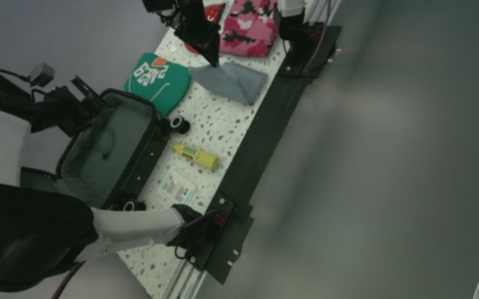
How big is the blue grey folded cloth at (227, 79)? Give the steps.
Real size ≈ 24.0 cm
Edge pixels: (188, 66), (260, 90)
Apparent size = √((260 − 188)² + (90 − 66)²) = 76 px
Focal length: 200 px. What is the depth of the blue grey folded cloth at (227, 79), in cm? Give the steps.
Distance from the camera = focal length × real size / apparent size = 200 × 24.0 / 76 = 63.2 cm
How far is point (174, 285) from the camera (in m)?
0.57
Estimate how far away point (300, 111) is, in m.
0.57
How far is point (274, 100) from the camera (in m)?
0.62
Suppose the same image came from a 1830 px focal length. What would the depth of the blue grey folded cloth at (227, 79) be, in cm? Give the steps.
Distance from the camera = focal length × real size / apparent size = 1830 × 24.0 / 76 = 577.9 cm
